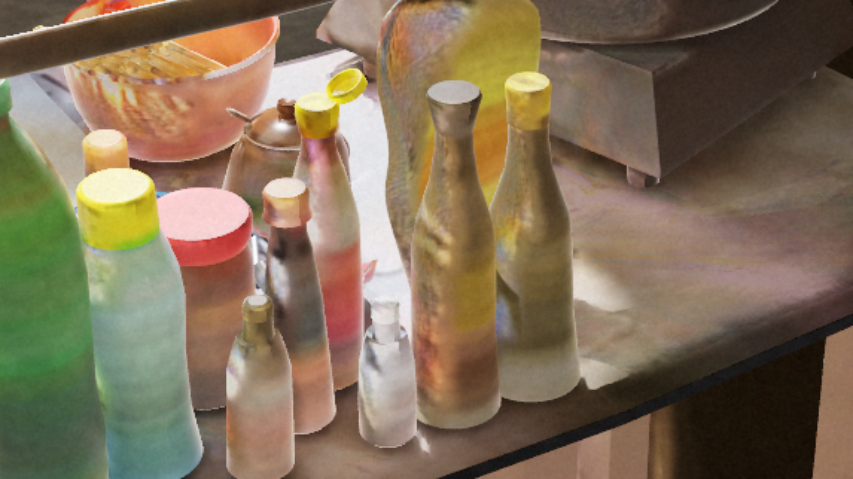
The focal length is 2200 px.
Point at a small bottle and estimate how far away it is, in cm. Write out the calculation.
Position in the image: (252, 369)
Edge pixels: (226, 386), (291, 386)
Size in pixels = 291 - 226 = 65 px
Actual size ≈ 4.6 cm
Distance from the camera = focal length * actual size / size in pixels = 2200 * 4.6 / 65 = 155.7 cm
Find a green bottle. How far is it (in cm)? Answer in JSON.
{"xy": [30, 244], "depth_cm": 142.4}
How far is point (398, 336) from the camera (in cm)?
157.7
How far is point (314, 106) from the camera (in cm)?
157.4
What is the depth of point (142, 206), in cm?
150.0
